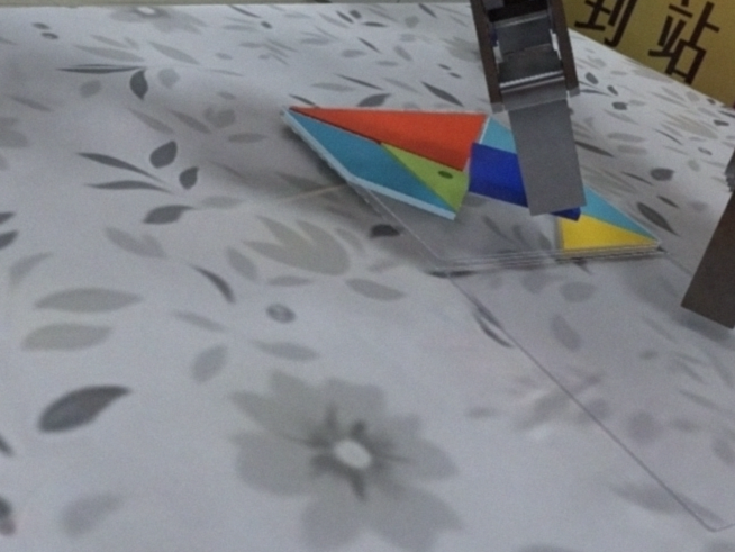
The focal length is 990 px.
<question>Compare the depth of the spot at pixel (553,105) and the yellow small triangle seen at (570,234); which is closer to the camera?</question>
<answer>The spot at pixel (553,105).</answer>
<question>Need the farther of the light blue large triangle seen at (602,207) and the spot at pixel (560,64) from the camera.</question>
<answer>The light blue large triangle seen at (602,207).</answer>
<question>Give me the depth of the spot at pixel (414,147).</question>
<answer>49.8 cm.</answer>
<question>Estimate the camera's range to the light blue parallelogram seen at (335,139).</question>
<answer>47.7 cm.</answer>
